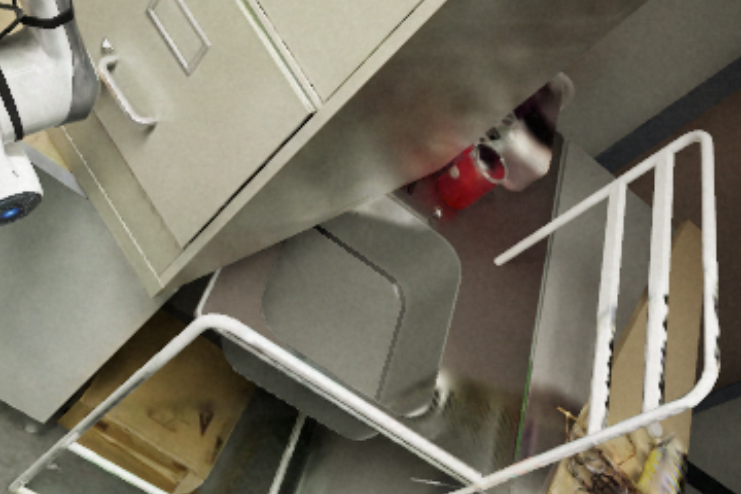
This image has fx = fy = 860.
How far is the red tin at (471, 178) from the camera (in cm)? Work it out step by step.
Physical size ≈ 13.9 cm
Opposite edges: (444, 201), (501, 154)
Size in pixels = √((501 - 444)² + (201 - 154)²) = 74 px
Distance from the camera = focal length · physical size / size in pixels = 860 · 13.9 / 74 = 161.5 cm
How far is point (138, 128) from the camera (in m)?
1.03
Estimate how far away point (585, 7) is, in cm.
109.7
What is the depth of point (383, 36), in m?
0.79
